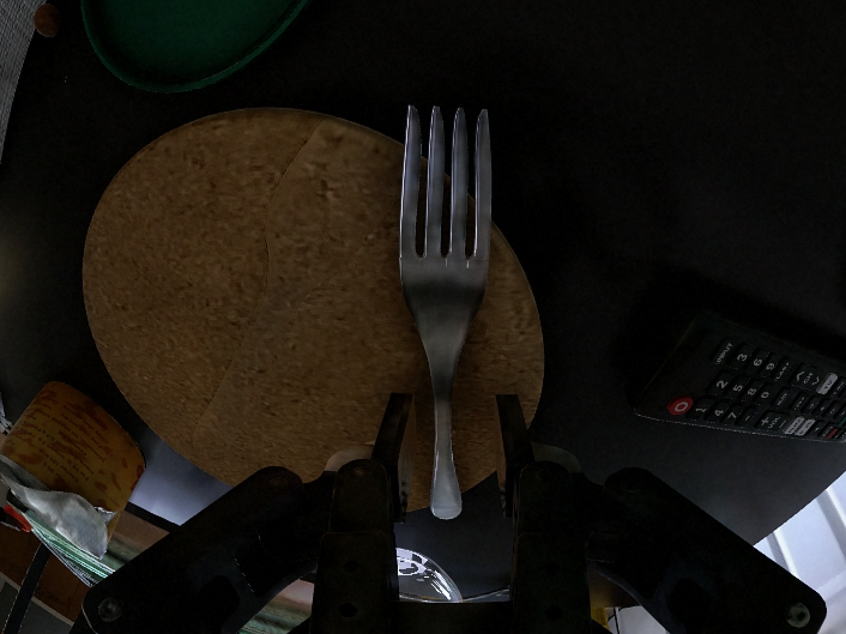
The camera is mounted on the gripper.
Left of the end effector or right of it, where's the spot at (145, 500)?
left
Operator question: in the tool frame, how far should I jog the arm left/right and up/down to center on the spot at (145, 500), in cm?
23 cm to the left; 12 cm down
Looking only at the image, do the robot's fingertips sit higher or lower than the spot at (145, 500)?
higher
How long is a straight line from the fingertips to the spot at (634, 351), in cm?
7 cm
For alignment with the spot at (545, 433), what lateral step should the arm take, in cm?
4 cm to the right
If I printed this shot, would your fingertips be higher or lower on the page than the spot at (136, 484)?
higher
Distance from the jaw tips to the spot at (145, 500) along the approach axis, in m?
0.05 m
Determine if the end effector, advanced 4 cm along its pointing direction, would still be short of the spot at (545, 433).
nope
